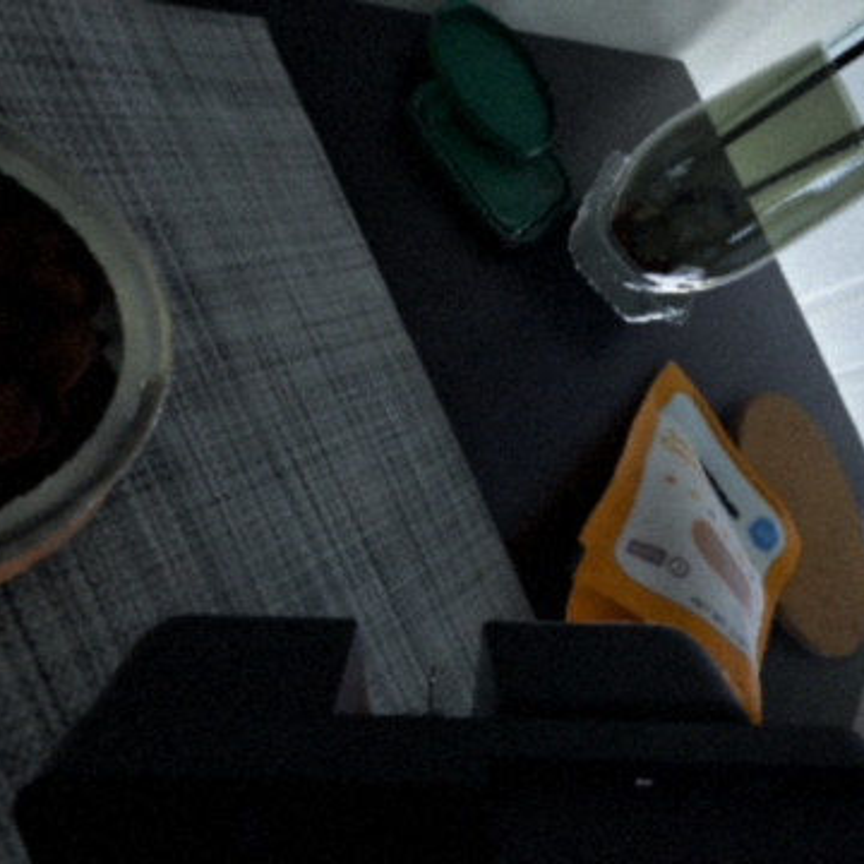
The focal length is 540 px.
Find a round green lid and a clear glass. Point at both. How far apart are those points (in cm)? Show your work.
Round green lid: pixel (481, 70), depth: about 28.3 cm
Clear glass: pixel (738, 147), depth: about 23.2 cm
Offset across the image: about 12.5 cm
Depth offset = 28.3 - 23.2 = 5.1 cm
Distance = sqrt(offset across the image^2 + depth offset^2) = sqrt(12.5^2 + 5.1^2) = 13.5 cm
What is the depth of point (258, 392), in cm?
17.7
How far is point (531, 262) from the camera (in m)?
0.28
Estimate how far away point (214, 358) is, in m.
0.17
